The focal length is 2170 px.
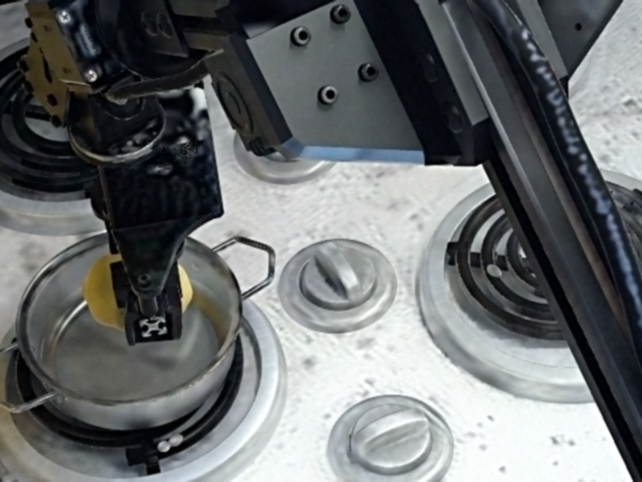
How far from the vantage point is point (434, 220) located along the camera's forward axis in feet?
3.383

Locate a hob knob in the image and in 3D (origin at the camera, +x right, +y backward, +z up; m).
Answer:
[343,273], at (0.010, -0.987, -0.015)

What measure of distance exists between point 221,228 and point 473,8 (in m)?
0.506

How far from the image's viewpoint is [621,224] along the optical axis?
0.529m

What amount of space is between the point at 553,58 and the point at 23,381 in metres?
0.470

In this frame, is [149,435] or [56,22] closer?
[56,22]

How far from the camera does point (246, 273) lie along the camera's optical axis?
3.335ft

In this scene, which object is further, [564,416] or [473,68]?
[564,416]

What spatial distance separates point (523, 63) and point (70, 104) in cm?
35.1

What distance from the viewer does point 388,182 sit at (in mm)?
1049

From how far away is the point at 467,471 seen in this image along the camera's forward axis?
936 mm

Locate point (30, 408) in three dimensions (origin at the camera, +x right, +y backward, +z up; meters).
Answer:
(-0.127, -0.951, -0.073)

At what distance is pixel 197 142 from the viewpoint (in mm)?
852

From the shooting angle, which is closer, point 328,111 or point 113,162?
point 328,111

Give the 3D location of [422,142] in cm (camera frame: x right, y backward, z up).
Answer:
(2.6, -55.0, 2.5)

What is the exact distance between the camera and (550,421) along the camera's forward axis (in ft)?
3.119

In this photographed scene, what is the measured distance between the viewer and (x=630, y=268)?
1.743 feet

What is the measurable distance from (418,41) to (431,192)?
19.93 inches
